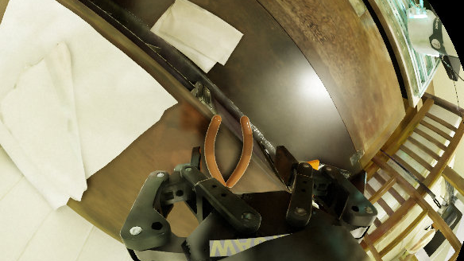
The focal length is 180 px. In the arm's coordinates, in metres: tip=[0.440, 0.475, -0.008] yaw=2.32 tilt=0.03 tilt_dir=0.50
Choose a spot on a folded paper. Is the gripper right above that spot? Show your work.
Folded paper: pixel (217, 36)
Where the gripper would land: (234, 143)
Offset right in the picture: about -0.005 m
Offset up in the picture: about 0.150 m
Picture right, in the arm's axes = (cos(yaw), sin(yaw)) = (cos(2.32), sin(2.32)) = (-0.681, 0.732)
Picture up, in the arm's axes = (-sin(yaw), cos(yaw)) = (-0.732, -0.681)
Move = offset right * picture right + offset up * picture up = -0.005 * (-0.681, 0.732) + 0.150 * (-0.732, -0.681) = (-0.106, -0.106) m
Target = tip + move = (0.440, 0.475) + (-0.106, -0.106) = (0.334, 0.369) m
Length of the move = sqrt((-0.106)^2 + (-0.106)^2) = 0.150 m
Lined up (within 0.02 m)? 0.150 >= 0.02, so no
